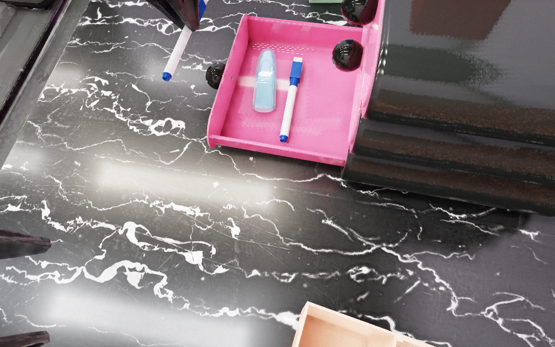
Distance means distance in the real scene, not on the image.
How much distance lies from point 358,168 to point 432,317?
147 millimetres

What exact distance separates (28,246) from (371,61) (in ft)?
0.865

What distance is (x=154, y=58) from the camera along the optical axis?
0.484m

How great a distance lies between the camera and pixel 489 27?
25.4 centimetres

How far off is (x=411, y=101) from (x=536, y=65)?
7.3 cm

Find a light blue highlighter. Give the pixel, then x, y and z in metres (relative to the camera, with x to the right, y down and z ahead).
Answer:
[265,95], at (-0.014, -0.090, 0.432)

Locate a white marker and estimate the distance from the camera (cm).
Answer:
(179,46), 37.2 cm

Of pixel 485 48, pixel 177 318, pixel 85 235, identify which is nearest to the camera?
pixel 485 48

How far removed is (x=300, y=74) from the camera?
1.465 feet

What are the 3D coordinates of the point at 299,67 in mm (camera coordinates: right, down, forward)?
(26, -126, 449)

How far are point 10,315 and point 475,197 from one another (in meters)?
0.456

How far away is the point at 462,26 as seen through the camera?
0.255 metres

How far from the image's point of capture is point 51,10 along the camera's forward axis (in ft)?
1.702

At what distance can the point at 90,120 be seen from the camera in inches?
17.62

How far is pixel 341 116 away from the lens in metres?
0.435

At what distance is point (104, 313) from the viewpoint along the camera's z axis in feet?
1.186

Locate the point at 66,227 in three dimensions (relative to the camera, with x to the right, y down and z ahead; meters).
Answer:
(-0.226, 0.058, 0.395)

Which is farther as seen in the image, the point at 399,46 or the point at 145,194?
the point at 145,194

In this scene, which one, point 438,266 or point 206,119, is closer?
point 438,266
